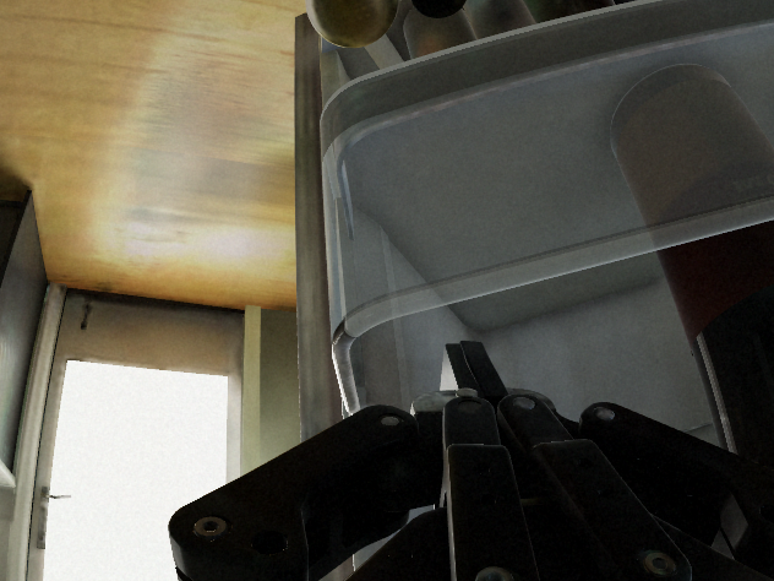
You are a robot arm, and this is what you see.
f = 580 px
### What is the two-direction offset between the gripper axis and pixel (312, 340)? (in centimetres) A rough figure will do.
5 centimetres left / 4 centimetres down.

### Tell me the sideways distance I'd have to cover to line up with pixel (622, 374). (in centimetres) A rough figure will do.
12 centimetres right.

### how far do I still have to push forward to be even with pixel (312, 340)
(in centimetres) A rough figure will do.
13 centimetres.

